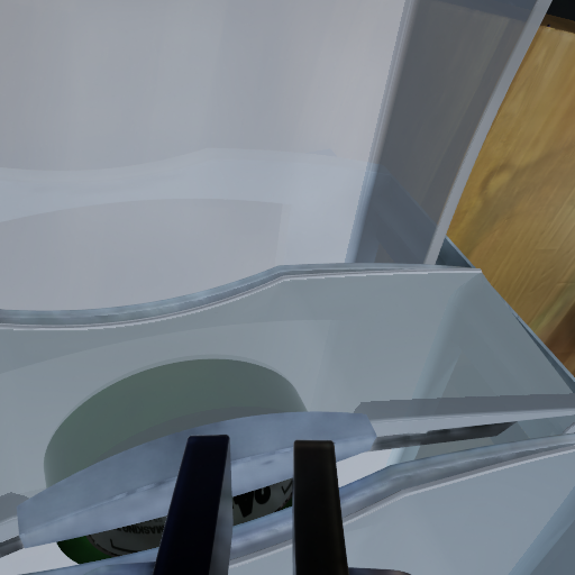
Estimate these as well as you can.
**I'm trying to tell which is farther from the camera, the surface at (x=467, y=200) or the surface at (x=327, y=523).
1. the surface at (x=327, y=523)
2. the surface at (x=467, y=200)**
2. the surface at (x=467, y=200)

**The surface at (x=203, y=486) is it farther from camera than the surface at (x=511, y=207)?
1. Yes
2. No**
2. No

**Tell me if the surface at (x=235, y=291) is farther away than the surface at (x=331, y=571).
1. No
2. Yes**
2. Yes

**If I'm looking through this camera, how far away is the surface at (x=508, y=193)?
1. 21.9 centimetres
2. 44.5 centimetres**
2. 44.5 centimetres

